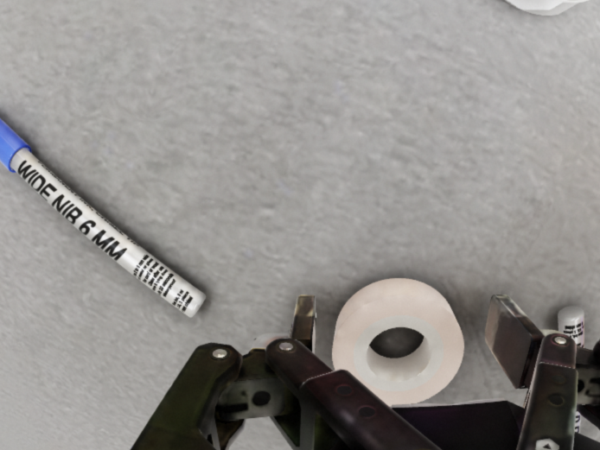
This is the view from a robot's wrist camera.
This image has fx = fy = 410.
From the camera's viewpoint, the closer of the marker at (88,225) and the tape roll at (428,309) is the tape roll.
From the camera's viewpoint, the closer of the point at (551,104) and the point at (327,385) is the point at (327,385).
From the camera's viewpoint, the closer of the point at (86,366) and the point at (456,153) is the point at (456,153).
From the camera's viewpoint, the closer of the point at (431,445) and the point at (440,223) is the point at (431,445).
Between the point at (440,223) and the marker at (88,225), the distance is 15.5 cm.
